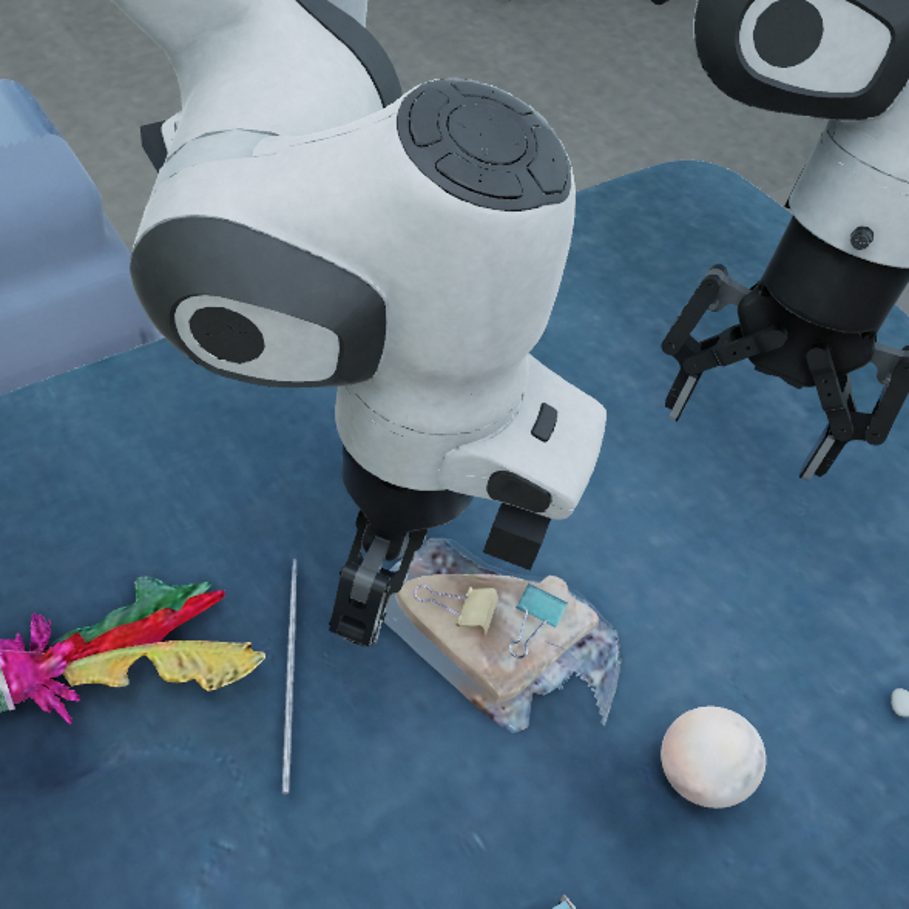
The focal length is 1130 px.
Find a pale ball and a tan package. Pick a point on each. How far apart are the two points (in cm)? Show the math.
Pale ball: pixel (709, 738), depth ≈ 69.8 cm
Tan package: pixel (576, 652), depth ≈ 77.2 cm
Gap across the image ≈ 8.0 cm
Depth gap = 77.2 − 69.8 = 7.4 cm
Distance = √(gap across the image² + depth gap²) = √(8.0² + 7.4²) = 10.9 cm
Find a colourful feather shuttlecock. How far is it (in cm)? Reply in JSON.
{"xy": [135, 631], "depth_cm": 75.4}
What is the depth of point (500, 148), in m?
0.420
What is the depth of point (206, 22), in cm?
48.7
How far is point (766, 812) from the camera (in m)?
0.738
